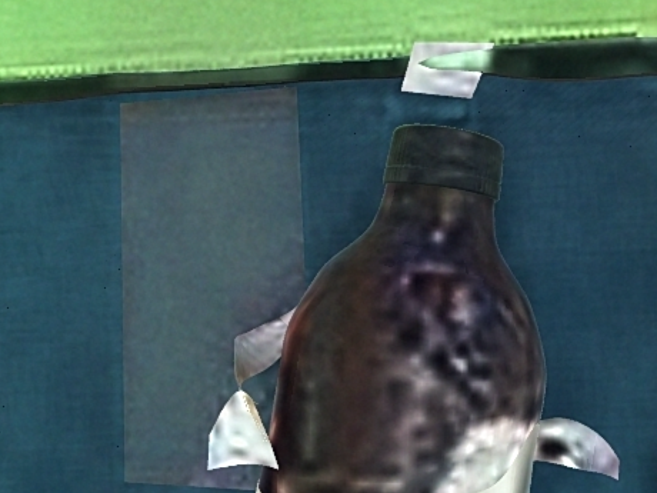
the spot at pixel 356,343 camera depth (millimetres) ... 176
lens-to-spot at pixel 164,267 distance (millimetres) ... 241
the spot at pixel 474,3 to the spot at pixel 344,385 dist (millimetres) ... 118
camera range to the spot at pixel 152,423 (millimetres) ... 240
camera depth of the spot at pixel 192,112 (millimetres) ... 242
